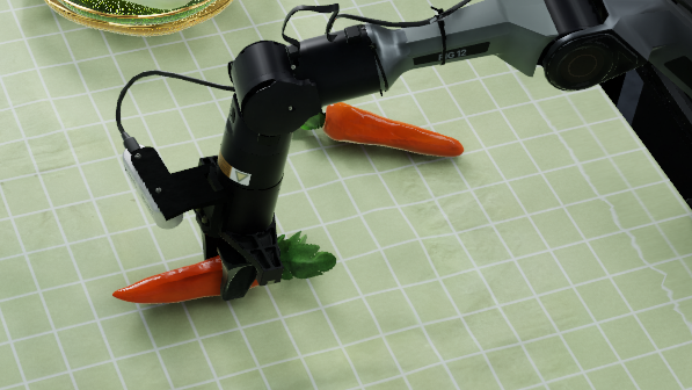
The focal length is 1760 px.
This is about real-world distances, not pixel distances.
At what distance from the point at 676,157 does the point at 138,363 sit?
95.8 cm

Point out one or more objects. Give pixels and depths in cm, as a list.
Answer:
- orange carrot (208, 279): 157.9 cm

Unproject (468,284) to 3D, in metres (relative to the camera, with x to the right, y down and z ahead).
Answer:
(0.114, 0.084, 1.641)

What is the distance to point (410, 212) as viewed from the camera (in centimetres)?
169.7

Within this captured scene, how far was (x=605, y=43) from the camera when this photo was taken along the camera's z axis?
143.0 centimetres

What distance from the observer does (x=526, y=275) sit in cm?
165.7

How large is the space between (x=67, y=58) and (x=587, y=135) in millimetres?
536

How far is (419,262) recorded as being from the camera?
165.2cm

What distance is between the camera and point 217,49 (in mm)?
1833

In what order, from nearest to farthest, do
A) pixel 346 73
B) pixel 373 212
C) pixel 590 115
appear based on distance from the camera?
pixel 346 73 → pixel 373 212 → pixel 590 115

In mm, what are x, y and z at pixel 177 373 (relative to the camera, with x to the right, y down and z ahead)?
(-147, 155, 1537)

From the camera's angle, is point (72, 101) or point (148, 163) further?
point (72, 101)

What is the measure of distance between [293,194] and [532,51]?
1.166 ft

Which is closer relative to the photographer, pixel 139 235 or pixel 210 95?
pixel 139 235

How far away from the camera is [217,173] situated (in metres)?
1.506

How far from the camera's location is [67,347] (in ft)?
5.068

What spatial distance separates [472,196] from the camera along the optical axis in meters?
1.721

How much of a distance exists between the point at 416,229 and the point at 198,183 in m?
0.267
